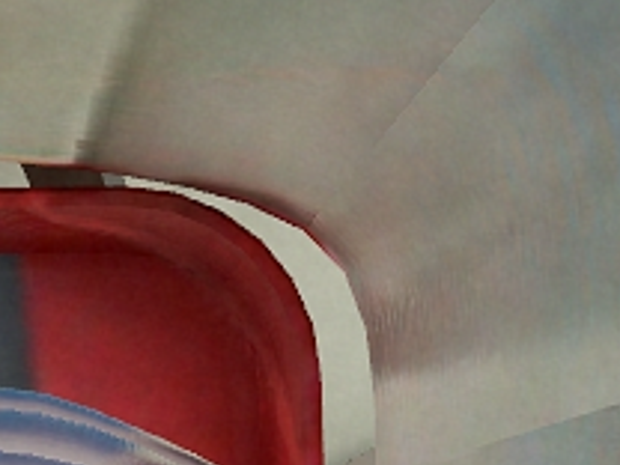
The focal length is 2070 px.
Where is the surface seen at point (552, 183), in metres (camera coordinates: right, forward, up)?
(0.022, 0.189, 0.004)

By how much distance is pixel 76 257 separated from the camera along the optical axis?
0.30 m

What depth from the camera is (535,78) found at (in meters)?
0.18

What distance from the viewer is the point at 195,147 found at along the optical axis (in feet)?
0.85

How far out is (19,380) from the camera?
11.65 inches

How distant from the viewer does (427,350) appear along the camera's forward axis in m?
0.25

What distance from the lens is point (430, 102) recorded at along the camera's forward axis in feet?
0.68

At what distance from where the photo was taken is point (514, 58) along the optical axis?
0.18 meters

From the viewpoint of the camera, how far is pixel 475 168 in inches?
8.27

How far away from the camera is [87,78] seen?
0.768 feet
